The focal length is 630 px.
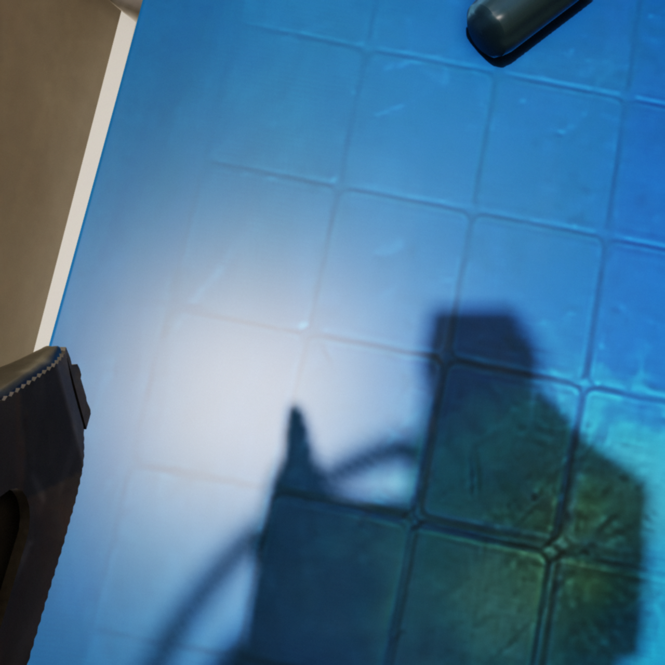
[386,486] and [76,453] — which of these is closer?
[76,453]

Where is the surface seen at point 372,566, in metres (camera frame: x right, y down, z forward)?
(0.014, 0.083, 0.225)

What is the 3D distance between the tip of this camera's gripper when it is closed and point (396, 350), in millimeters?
151

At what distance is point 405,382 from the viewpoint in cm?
23.4

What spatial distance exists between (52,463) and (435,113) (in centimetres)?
21.3

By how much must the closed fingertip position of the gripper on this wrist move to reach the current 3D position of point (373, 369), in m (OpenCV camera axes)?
(0.008, 0.008, 0.149)

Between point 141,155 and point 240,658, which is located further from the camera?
point 141,155

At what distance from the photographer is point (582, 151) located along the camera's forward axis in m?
0.246

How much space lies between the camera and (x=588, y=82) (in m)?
0.250

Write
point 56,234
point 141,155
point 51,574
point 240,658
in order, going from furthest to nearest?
point 56,234 > point 141,155 > point 240,658 > point 51,574

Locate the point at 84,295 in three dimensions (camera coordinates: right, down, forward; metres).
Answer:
(-0.093, -0.014, 0.238)

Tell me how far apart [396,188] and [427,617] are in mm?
157

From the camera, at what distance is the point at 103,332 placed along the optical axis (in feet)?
0.774

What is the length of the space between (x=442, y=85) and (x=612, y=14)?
7.5 centimetres

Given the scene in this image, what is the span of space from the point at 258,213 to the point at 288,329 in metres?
0.046

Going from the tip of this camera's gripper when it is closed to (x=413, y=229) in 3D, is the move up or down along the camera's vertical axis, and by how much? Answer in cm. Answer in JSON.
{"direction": "up", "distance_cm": 4.5}

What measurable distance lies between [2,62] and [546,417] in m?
0.512

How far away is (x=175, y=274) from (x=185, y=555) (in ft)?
0.336

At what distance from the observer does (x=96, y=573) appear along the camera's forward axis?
0.224 metres

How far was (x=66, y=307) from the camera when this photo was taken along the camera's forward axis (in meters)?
0.237

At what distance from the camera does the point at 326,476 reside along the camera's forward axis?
0.229 m

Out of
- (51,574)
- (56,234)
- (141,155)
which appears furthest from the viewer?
(56,234)

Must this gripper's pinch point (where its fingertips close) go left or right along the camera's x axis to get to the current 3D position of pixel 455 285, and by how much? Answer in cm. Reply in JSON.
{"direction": "right", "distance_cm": 3.9}

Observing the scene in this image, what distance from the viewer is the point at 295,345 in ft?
0.772

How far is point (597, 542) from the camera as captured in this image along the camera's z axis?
226mm

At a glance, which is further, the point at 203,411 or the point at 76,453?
the point at 203,411

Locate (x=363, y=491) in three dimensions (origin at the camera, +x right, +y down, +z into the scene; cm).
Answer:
(1.1, 5.7, 22.8)
